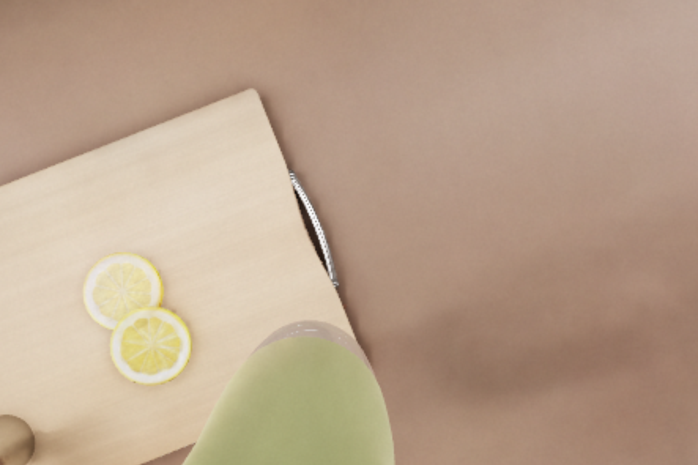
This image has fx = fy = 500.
width across the lemon slice near (x=136, y=275) - 6.1 cm
